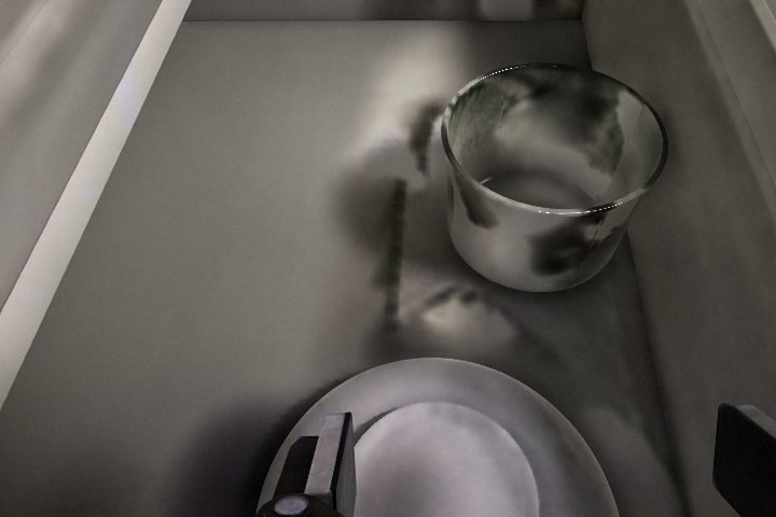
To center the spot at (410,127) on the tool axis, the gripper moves 0.025 m to the left and 0.083 m up.
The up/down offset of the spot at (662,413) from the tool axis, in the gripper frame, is 0.053 m down.
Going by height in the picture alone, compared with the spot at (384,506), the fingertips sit higher.
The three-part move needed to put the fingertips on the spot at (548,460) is 0.026 m to the right, 0.049 m down and 0.072 m forward.
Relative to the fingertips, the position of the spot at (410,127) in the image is higher.
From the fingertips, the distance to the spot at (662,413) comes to 0.163 m.
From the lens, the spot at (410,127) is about 0.416 m away.
